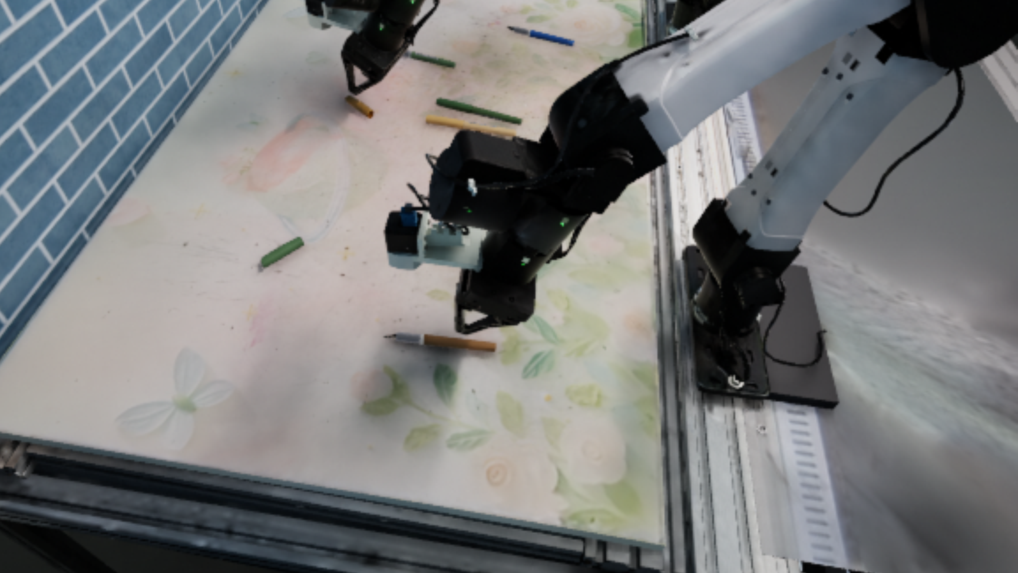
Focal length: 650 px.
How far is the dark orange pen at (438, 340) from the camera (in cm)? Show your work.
True size ≈ 11.9 cm
Edges: (388, 335), (496, 347)
Apparent size = √((496 - 388)² + (347 - 335)²) = 109 px
Distance = focal length · true size / apparent size = 650 · 11.9 / 109 = 71.0 cm
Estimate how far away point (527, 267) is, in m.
0.568
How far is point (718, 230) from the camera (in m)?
0.618
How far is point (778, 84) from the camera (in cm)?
104.4
